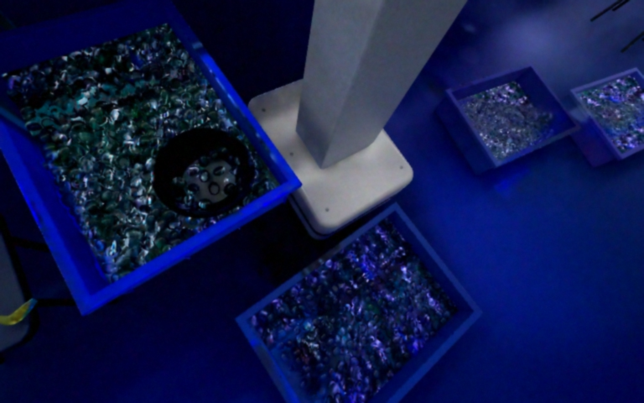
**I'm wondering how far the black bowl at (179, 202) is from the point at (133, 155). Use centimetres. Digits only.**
15.6

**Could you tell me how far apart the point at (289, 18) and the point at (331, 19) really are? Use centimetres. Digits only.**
120.1

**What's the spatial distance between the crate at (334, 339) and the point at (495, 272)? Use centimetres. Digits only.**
83.0

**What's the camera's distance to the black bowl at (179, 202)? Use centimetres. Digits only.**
56.8

